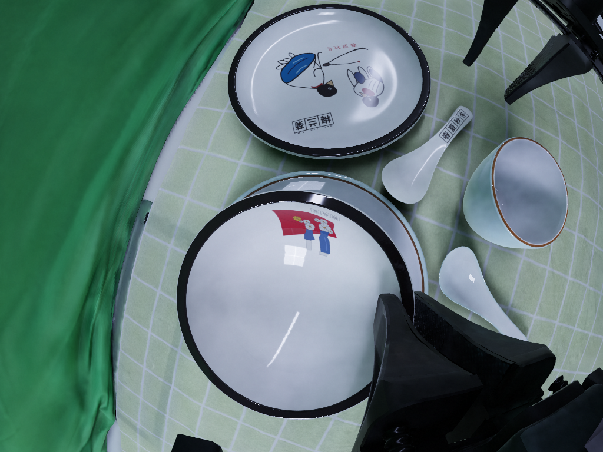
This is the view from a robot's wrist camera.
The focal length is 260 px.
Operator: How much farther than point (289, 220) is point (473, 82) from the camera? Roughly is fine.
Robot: 0.06m
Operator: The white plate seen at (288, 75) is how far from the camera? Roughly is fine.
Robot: 0.22m
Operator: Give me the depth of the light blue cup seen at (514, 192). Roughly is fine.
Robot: 0.17m
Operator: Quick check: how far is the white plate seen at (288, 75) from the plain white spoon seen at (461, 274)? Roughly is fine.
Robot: 0.24m
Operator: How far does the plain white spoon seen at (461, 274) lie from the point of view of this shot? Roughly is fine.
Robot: 0.18m
